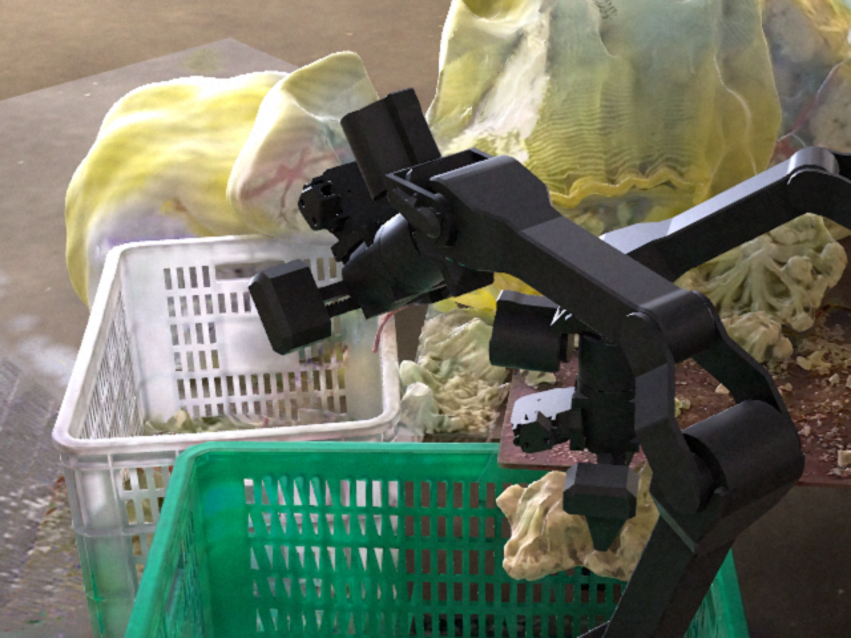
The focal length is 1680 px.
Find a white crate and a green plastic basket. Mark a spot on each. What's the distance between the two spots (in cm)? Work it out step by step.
White crate: pixel (99, 424), depth: about 189.3 cm
Green plastic basket: pixel (224, 557), depth: about 173.6 cm
Offset in the image plane: about 20.4 cm
Depth offset = 189.3 - 173.6 = 15.7 cm
Total distance = sqrt(offset in the image plane^2 + depth offset^2) = sqrt(20.4^2 + 15.7^2) = 25.7 cm
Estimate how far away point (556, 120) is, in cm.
179.6
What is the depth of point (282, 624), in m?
1.775
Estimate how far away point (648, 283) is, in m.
1.005
